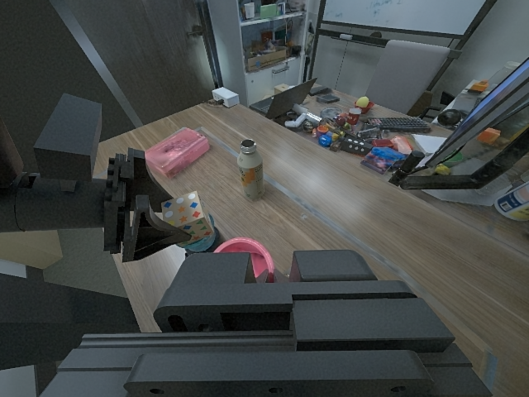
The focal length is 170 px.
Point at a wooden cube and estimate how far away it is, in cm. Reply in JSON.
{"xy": [196, 215], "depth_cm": 25.4}
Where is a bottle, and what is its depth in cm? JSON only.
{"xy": [250, 175], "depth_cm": 44.1}
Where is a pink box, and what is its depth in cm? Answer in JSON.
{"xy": [175, 157], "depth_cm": 57.3}
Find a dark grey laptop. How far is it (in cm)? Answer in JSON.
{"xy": [283, 106], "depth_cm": 97.2}
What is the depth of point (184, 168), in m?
0.623
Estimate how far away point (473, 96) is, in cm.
119.4
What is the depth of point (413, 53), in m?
1.169
